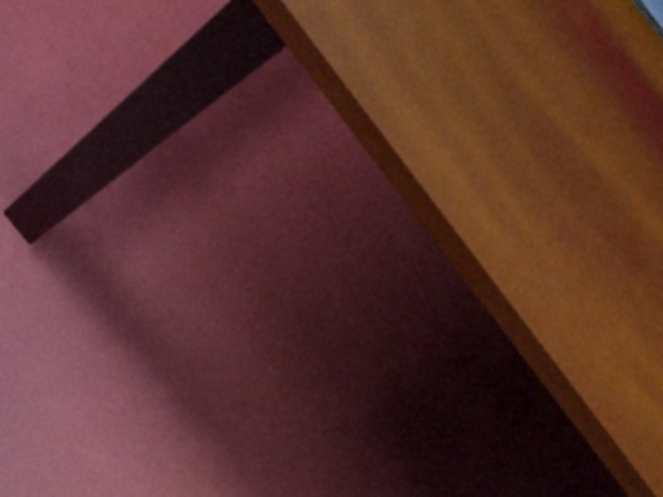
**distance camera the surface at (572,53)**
86.8 cm.

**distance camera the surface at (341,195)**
160.8 cm.

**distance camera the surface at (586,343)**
84.1 cm.

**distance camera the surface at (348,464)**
156.1 cm.

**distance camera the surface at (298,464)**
154.1 cm.

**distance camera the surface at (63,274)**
148.2 cm.

